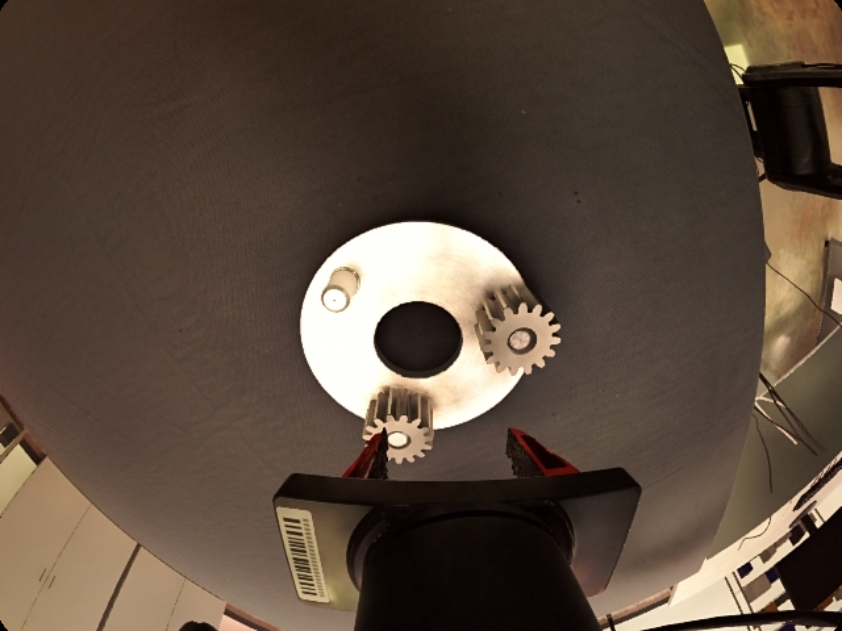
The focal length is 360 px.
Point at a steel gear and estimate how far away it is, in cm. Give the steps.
Location: (492, 327)
Edge pixels: (496, 289), (533, 363)
Apparent size = sqrt((533 - 496)**2 + (363 - 289)**2) = 83 px
Physical size ~ 4.4 cm
Distance = focal length * physical size / apparent size = 360 * 4.4 / 83 = 19.1 cm
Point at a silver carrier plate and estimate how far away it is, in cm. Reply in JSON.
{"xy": [351, 360], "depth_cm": 20.9}
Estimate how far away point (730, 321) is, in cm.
20.8
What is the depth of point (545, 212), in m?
0.179
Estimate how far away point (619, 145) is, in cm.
16.1
